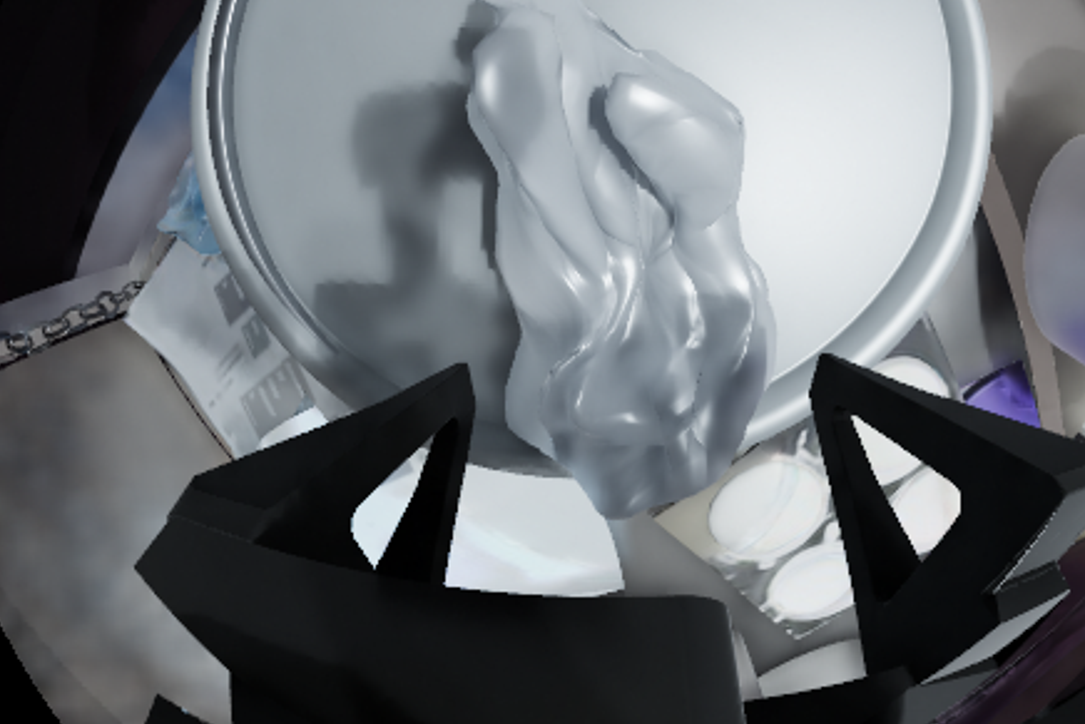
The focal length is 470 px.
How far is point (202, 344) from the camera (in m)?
0.371
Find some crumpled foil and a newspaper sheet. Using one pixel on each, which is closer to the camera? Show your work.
Crumpled foil: pixel (640, 200), depth ≈ 13.0 cm
Newspaper sheet: pixel (182, 329), depth ≈ 35.9 cm
Comparison: 13.0 < 35.9
Answer: crumpled foil
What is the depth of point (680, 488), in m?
0.131
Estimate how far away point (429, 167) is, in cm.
16.7
